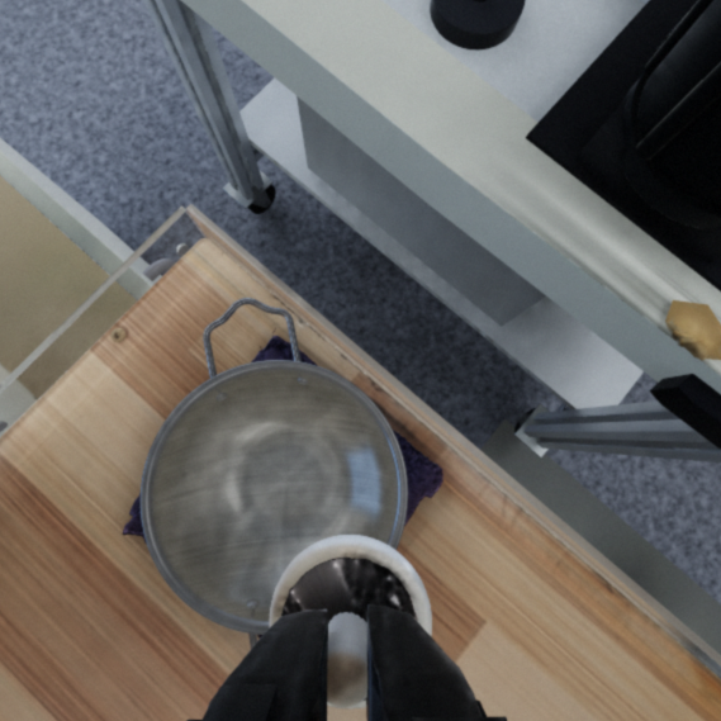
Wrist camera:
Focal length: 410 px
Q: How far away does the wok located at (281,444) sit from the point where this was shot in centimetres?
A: 18.5 cm
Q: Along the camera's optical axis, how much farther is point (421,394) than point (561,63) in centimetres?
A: 45.1 cm
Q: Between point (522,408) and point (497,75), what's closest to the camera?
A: Point (497,75)
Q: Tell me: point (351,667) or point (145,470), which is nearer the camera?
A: Point (351,667)
